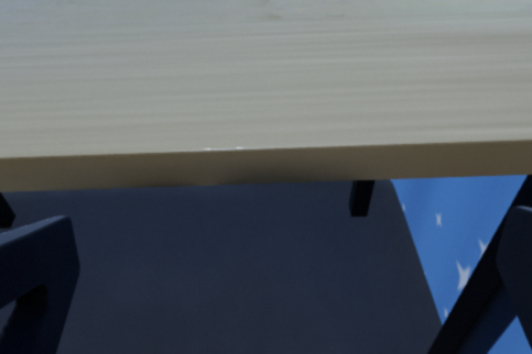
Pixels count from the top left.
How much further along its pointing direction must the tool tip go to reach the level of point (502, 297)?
approx. 257 mm

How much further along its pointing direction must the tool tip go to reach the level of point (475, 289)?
approx. 288 mm

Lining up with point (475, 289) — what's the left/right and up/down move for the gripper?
217 mm right / 262 mm down

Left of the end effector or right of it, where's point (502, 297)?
right

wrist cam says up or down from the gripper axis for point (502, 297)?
down

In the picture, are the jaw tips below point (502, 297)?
no

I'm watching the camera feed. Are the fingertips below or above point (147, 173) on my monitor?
below

